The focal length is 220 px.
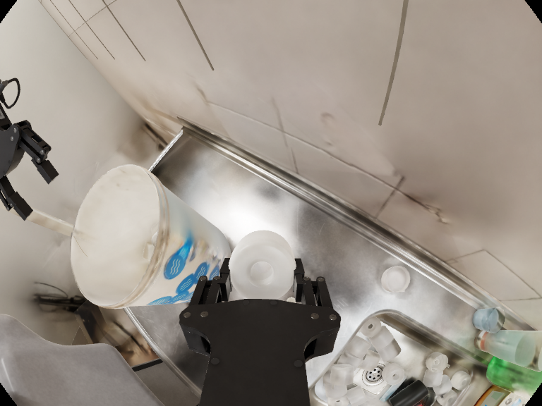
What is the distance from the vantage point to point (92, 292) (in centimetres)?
25.3

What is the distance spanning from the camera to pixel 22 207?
140mm

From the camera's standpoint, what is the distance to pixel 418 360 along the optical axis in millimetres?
395

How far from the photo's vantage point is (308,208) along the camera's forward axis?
1.635 feet

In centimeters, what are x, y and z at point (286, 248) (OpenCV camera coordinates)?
(1.2, 3.3, 16.1)

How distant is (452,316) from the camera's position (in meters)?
0.335

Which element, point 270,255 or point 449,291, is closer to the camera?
point 270,255

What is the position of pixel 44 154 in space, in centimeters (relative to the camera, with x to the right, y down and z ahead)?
(-22.0, -4.8, 13.4)

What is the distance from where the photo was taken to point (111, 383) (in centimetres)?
20.5

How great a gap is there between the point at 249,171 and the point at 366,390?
26.20 inches

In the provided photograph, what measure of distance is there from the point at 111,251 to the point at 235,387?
0.429 metres

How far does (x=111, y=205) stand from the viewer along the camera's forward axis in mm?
355

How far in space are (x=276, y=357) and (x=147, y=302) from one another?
269 mm

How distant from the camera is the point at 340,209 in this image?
46.8cm

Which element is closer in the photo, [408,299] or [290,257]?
[290,257]

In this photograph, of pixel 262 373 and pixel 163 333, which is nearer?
pixel 262 373

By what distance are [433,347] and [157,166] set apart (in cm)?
97.3
